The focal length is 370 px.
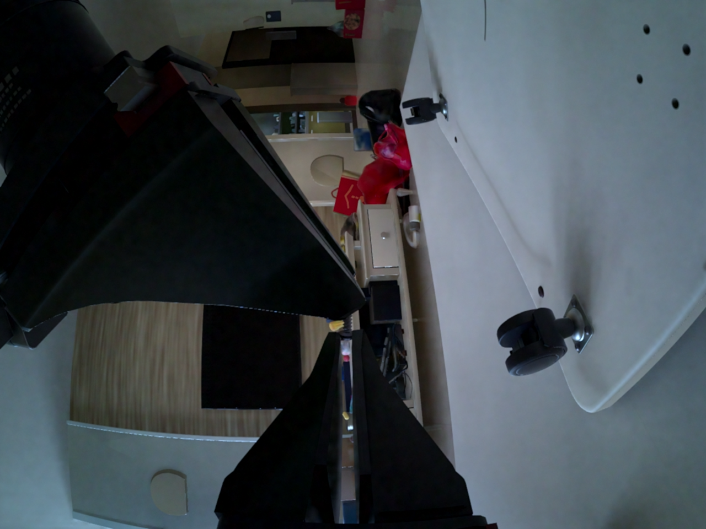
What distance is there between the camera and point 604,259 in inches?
6.98

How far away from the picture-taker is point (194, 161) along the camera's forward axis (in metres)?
0.078

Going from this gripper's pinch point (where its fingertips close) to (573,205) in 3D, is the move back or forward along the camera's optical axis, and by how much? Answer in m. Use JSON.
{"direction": "forward", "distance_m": 0.059}

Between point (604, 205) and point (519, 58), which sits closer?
point (604, 205)

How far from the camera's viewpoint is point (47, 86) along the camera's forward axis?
0.069 meters

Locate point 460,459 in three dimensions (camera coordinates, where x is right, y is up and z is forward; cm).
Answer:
(18.0, -32.6, 53.3)

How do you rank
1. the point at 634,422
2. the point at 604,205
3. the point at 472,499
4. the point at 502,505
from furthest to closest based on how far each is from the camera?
the point at 472,499 > the point at 502,505 > the point at 634,422 > the point at 604,205

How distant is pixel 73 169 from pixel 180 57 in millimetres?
42

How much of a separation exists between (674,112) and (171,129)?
17.0 centimetres

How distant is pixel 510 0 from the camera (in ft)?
0.623

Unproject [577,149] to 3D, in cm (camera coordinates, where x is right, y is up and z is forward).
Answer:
(13.2, 6.8, 18.0)

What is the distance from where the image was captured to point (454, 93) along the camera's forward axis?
40.3cm

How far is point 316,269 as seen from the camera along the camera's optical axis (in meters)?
0.110

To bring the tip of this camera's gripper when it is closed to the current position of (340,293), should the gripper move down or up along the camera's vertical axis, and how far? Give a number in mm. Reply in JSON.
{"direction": "up", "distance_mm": 28}

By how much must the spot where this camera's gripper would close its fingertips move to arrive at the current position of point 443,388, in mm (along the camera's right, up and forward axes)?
(496, -644, 1743)

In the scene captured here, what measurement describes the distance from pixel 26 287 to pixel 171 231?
0.056 m

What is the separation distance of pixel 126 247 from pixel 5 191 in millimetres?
43

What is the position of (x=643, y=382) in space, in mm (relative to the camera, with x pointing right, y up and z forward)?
(204, -83, 191)

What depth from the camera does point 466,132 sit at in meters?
0.401

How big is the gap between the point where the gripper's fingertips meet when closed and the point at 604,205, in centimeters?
15.8

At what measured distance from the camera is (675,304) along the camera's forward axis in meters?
0.118

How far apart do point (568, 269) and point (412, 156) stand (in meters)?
0.624

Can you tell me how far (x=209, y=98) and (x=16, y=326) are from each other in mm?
134

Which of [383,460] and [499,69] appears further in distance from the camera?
[499,69]

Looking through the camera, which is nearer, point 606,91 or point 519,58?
point 606,91

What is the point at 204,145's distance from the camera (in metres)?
0.077

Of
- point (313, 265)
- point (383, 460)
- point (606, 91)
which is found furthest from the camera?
point (606, 91)
